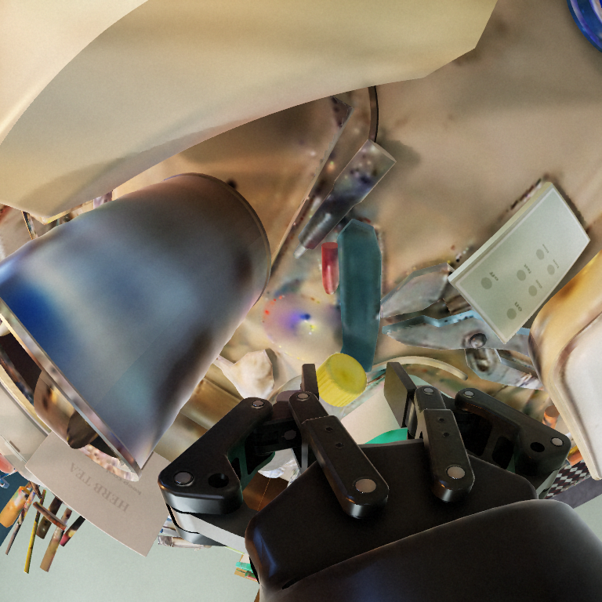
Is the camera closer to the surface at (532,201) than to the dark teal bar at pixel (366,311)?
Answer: Yes.
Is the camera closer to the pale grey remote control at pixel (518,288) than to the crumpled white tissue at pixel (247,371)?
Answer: Yes.
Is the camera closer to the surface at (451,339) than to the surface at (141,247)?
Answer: No.
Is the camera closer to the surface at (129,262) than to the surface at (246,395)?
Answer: Yes.
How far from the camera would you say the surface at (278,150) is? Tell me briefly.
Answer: 131 mm from the camera.
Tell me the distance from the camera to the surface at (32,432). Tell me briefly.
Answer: 149 mm.
